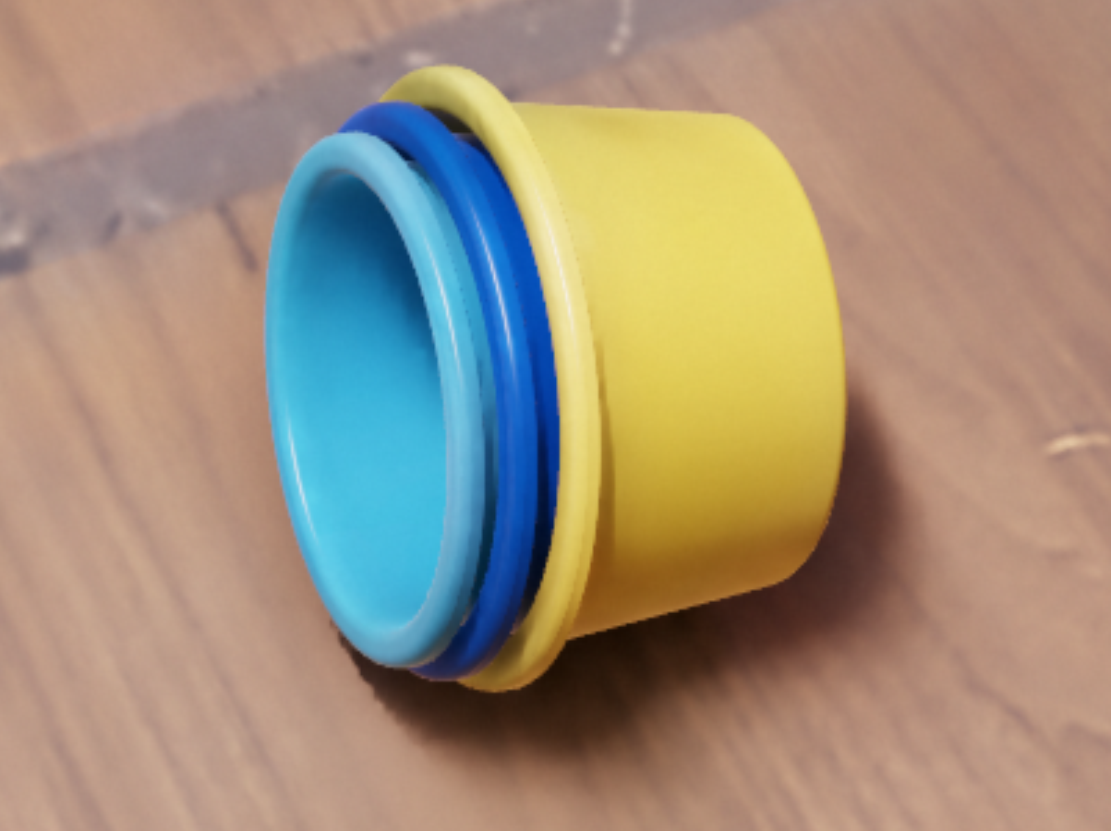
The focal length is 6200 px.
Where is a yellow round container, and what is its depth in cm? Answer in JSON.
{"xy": [685, 400], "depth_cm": 84.1}
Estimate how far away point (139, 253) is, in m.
0.925
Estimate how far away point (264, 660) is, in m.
0.888
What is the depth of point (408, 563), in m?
0.885
